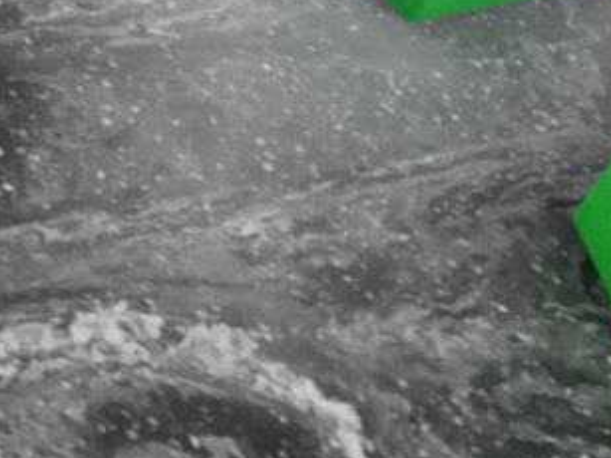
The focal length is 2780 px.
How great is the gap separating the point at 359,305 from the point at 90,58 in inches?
2.58

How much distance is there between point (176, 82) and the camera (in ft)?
1.64

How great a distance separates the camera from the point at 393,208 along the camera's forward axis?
0.50 meters

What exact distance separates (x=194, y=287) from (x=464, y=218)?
0.07 meters

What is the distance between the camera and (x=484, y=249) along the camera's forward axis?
0.51 m

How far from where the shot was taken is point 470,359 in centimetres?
48.5

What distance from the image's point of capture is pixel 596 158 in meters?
0.54

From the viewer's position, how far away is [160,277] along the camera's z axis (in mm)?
463

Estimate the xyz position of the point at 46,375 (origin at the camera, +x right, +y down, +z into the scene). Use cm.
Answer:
(-4.0, 2.3, 43.6)

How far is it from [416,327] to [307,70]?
0.203 ft

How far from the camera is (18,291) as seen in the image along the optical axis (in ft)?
1.46

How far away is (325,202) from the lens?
49.6 centimetres

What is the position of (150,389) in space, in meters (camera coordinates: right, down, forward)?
(-0.025, 0.025, 0.445)

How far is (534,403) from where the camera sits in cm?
48.4

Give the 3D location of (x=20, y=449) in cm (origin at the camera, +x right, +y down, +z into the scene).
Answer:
(-4.3, 3.3, 42.4)
